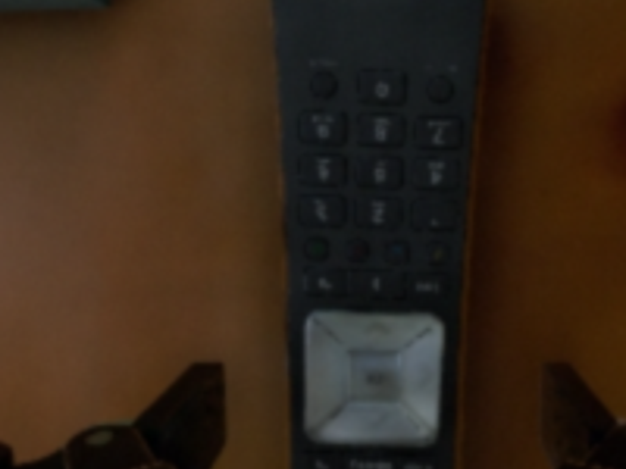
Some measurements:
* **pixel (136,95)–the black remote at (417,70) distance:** 82 mm
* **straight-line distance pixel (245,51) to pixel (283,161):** 42 mm
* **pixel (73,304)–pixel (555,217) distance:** 142 mm
